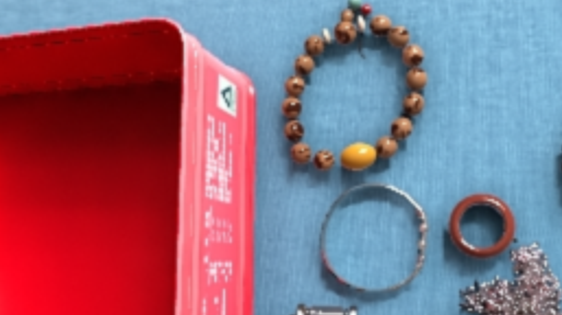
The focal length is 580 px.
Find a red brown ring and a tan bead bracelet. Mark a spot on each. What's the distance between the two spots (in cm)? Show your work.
Red brown ring: at (455, 230), depth ≈ 25.5 cm
Tan bead bracelet: at (383, 27), depth ≈ 27.6 cm
Difference in the image plane ≈ 10.0 cm
Depth difference = 27.6 - 25.5 = 2.1 cm
Total distance = √(difference in the image plane² + depth difference²) = √(10.0² + 2.1²) = 10.2 cm
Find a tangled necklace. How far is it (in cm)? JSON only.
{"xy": [508, 300], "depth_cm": 25.1}
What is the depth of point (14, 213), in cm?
32.0
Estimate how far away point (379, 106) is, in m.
0.281
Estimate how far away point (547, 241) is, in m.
0.254
